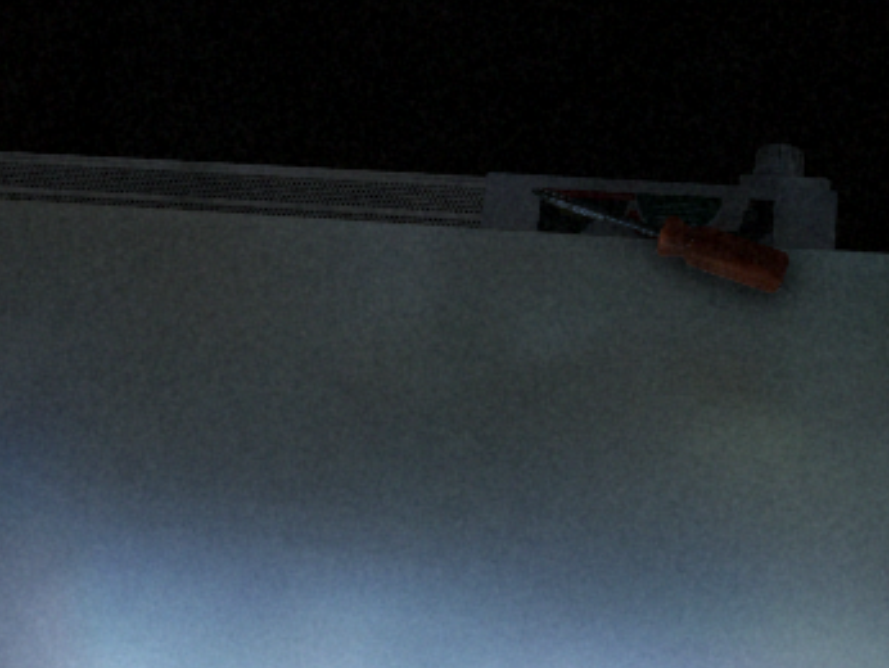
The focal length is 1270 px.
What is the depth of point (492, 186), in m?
1.137
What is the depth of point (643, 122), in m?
1.791
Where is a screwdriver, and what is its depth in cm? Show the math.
Pixel: (705, 253)
Opposite edges: (532, 190), (784, 274)
Apparent size = sqrt((784 - 532)^2 + (274 - 190)^2) = 266 px
Actual size: about 18.9 cm
Distance from the camera = focal length * actual size / apparent size = 1270 * 18.9 / 266 = 90.2 cm
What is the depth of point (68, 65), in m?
1.868
